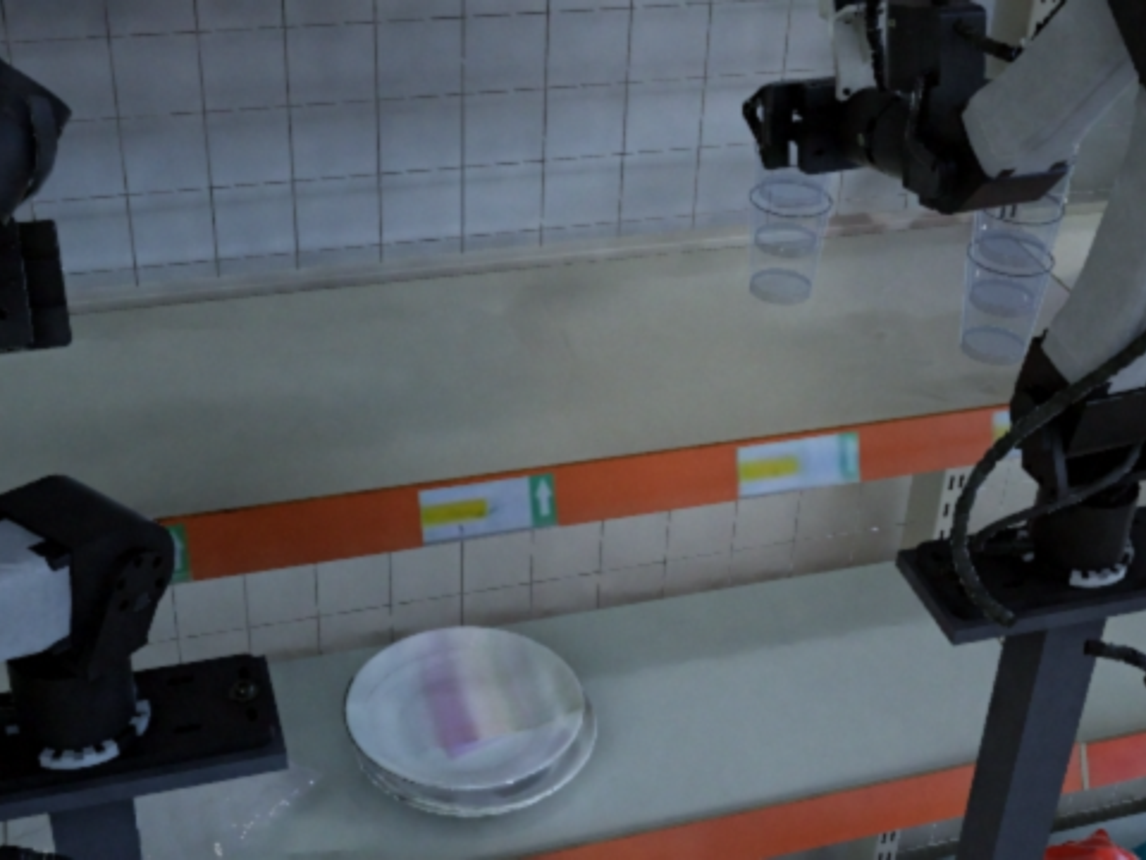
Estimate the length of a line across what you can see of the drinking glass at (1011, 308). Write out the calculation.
Physical span ≈ 5.9 cm
Edges: (962, 300), (1038, 313)
Span in pixels = sqrt((1038 - 962)^2 + (313 - 300)^2) = 77 px
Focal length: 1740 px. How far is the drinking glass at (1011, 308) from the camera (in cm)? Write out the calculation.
Depth = focal length * physical span / span in pixels = 1740 * 5.9 / 77 = 133.3 cm
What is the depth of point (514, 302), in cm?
140.6
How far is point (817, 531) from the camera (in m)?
1.82
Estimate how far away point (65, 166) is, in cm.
134.0
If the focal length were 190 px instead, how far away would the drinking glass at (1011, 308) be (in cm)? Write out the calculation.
Depth = focal length * physical span / span in pixels = 190 * 5.9 / 77 = 14.6 cm
